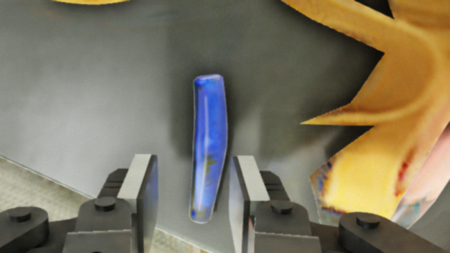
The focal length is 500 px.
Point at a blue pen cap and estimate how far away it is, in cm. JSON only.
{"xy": [208, 103], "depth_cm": 16.8}
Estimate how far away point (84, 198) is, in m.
0.48
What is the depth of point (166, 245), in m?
0.47
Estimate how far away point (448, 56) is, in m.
0.15
